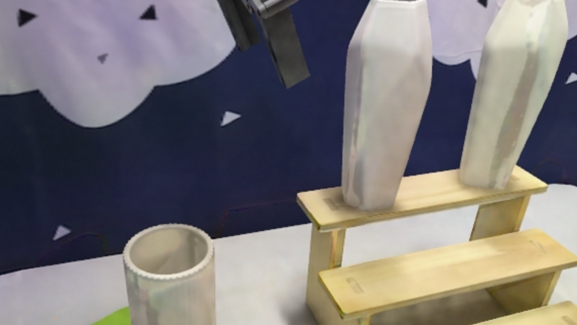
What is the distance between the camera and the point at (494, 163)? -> 580 mm
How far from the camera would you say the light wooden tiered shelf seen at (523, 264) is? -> 570 mm
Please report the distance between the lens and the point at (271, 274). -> 694 mm
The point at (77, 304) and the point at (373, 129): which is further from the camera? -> the point at (77, 304)
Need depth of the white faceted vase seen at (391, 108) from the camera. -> 477 mm
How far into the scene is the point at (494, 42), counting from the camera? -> 524 mm
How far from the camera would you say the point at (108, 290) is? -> 642 mm
